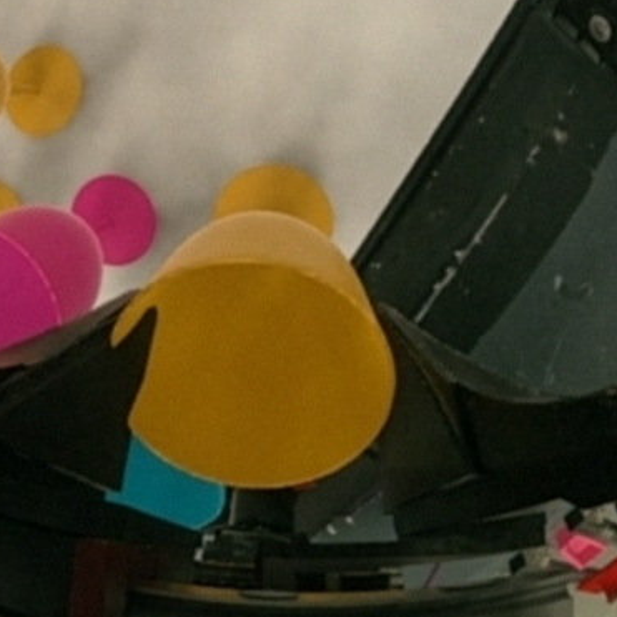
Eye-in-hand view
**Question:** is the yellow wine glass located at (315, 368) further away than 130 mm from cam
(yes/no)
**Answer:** yes

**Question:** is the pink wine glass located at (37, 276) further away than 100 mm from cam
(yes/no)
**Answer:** yes

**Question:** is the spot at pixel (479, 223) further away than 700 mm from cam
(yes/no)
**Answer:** no

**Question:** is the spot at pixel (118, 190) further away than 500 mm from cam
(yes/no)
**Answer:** no

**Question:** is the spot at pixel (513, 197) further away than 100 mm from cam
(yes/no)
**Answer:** yes

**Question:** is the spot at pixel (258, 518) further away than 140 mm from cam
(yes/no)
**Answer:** yes

